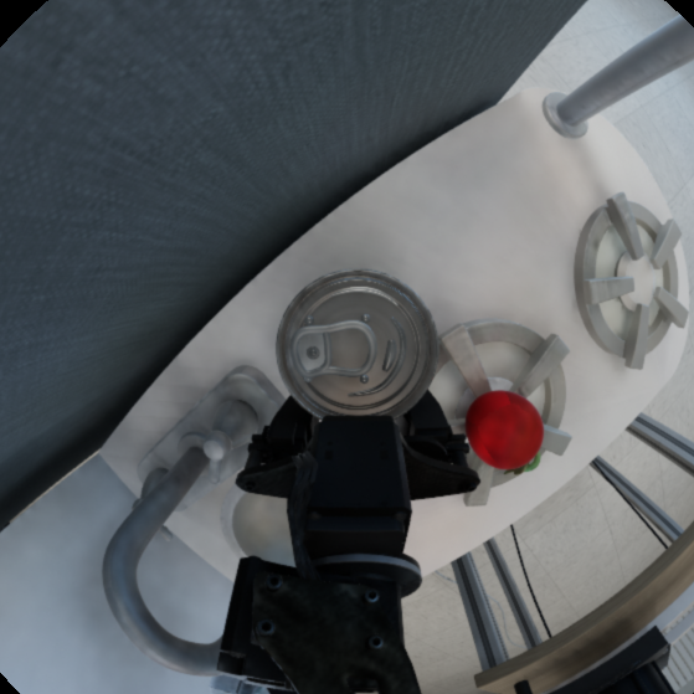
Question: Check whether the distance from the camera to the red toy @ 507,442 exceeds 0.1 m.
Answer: yes

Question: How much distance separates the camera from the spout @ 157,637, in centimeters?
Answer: About 8 cm from the camera.

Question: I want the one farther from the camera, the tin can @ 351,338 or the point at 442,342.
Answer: The point at 442,342, it's more distant.

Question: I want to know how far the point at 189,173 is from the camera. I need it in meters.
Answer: Approximately 0.09 m.

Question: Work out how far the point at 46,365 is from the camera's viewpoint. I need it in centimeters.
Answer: The camera is 10 cm from the point at 46,365.

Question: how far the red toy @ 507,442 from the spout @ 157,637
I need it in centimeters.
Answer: Somewhere around 20 cm.

